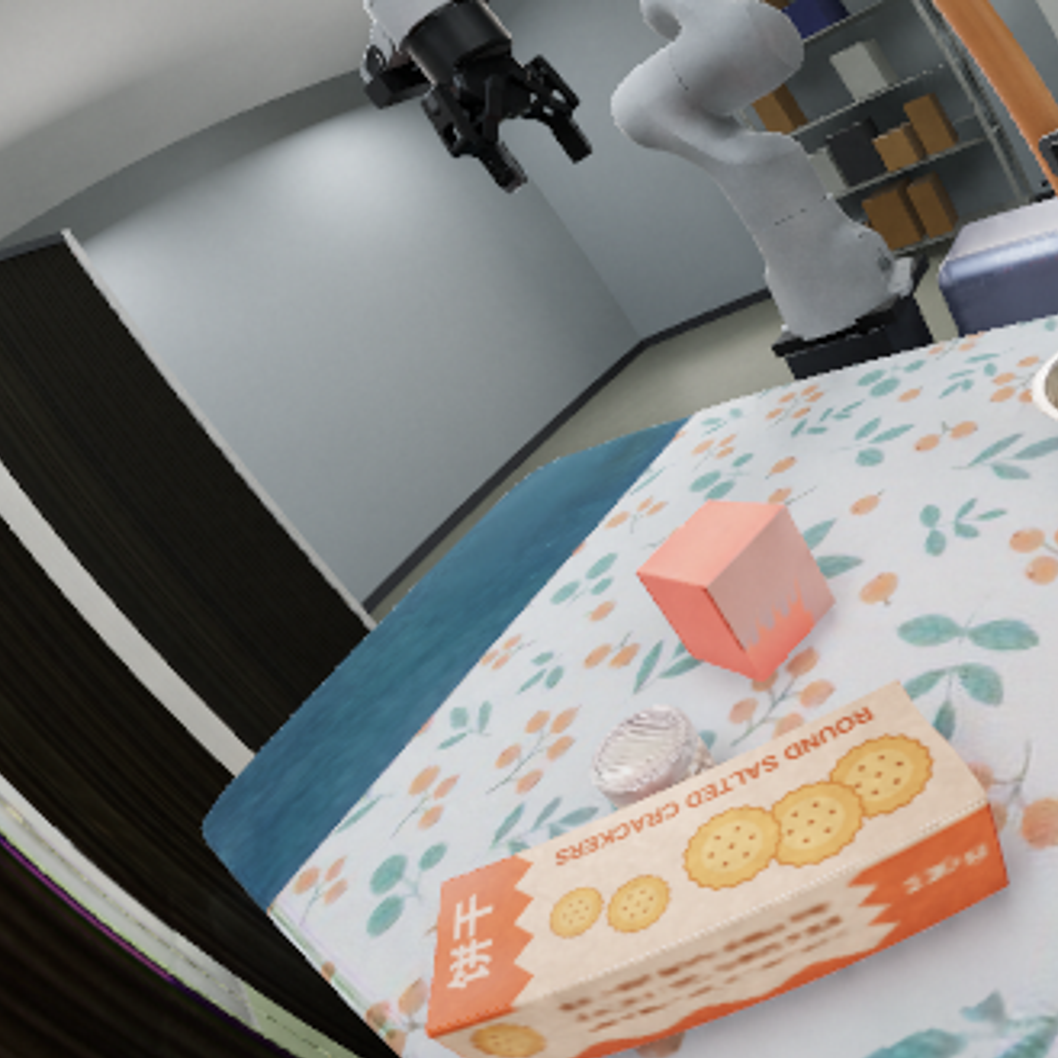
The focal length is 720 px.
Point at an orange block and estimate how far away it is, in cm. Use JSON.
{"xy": [738, 586], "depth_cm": 36.5}
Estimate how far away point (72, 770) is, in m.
0.74
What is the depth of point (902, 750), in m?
0.23
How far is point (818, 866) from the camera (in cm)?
20.9
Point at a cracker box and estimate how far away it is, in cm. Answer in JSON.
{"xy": [818, 898], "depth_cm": 20.8}
